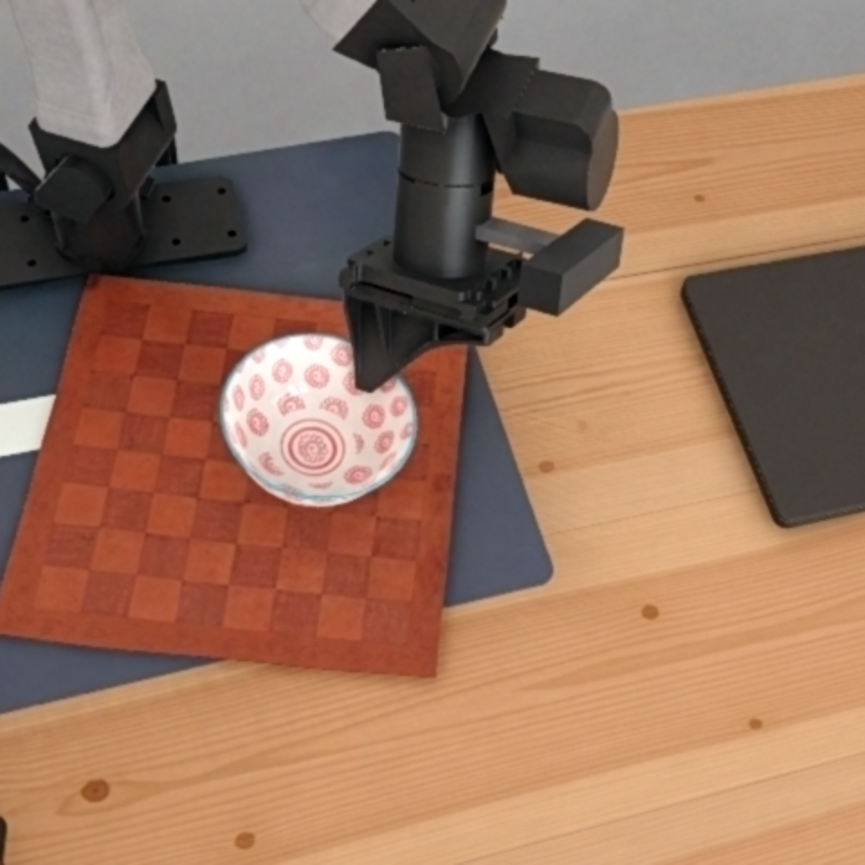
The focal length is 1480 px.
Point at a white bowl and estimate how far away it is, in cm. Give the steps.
Position in the image: (332, 455)
Opposite edges: (236, 365), (394, 475)
Size in the image = sqrt((394 - 236)^2 + (475 - 365)^2) = 193 px
Physical size: about 11.9 cm
Depth = focal length * physical size / size in the image = 1480 * 11.9 / 193 = 91.3 cm
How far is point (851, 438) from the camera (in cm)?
105.3
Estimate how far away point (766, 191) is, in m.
1.18
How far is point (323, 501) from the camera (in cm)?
87.9
